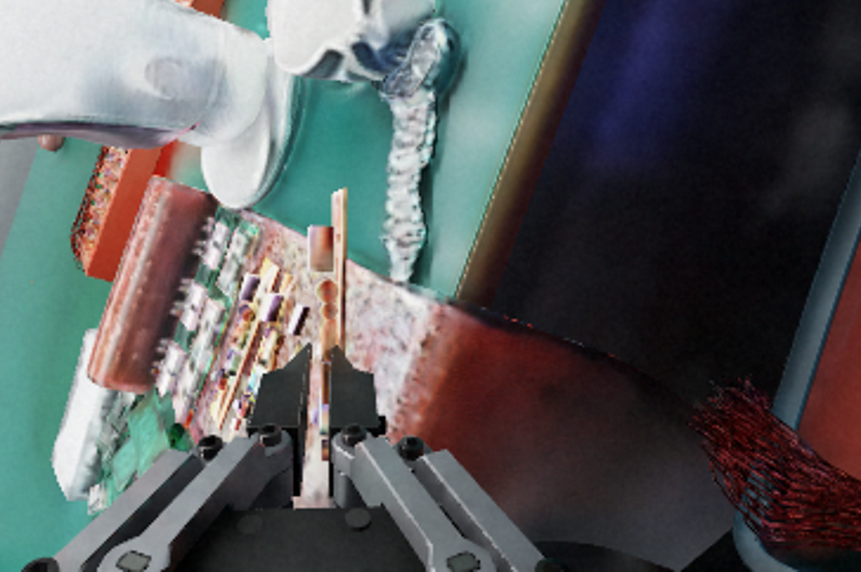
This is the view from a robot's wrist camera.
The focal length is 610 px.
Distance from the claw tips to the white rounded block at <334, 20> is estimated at 15 centimeters.
